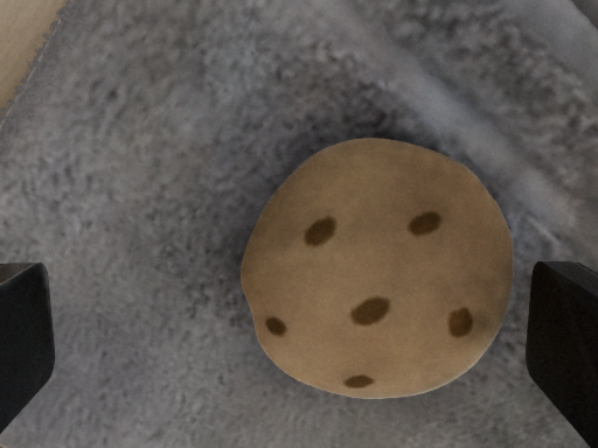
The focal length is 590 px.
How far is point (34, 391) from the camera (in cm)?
10.1
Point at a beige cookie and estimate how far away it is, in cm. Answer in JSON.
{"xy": [368, 238], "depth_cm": 10.4}
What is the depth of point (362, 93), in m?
0.12
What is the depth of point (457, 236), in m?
0.10
